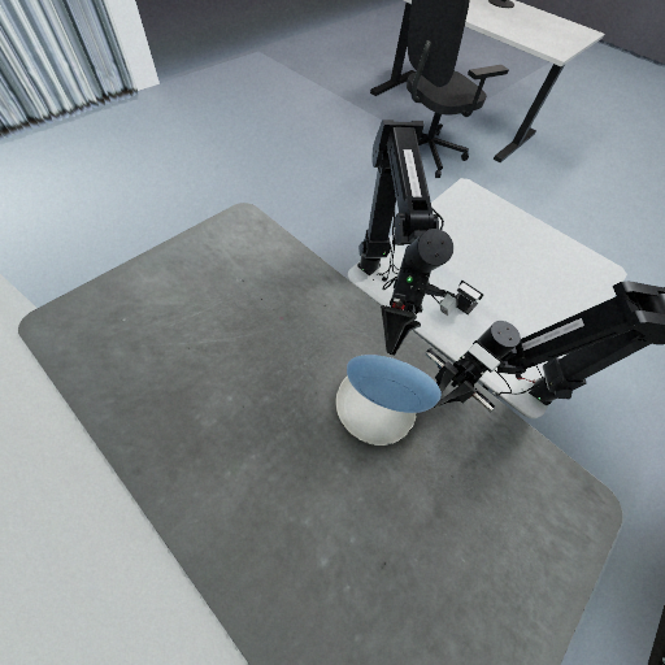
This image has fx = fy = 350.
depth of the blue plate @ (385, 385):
0.680 metres
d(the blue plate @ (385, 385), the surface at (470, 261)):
0.688 metres
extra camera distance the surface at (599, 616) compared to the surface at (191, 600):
0.714 metres
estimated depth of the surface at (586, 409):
1.766 metres
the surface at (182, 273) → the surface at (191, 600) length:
0.799 metres
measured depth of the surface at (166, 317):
0.965 metres
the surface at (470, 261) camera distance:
1.165 metres
